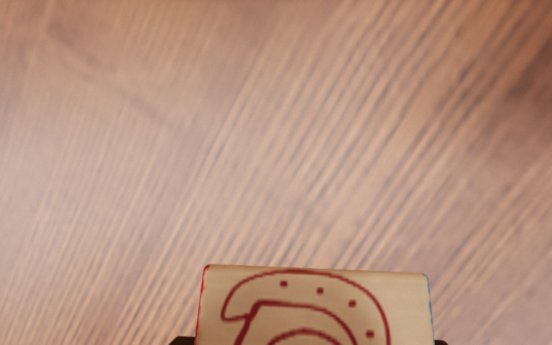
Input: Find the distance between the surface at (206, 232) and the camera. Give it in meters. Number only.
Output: 0.178
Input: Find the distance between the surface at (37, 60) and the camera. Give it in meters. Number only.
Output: 0.172
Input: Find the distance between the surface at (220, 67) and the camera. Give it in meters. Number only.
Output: 0.159
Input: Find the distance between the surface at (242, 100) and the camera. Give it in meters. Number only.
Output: 0.161
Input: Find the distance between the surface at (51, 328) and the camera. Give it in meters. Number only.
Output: 0.206
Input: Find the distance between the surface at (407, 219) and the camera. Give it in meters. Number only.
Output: 0.161
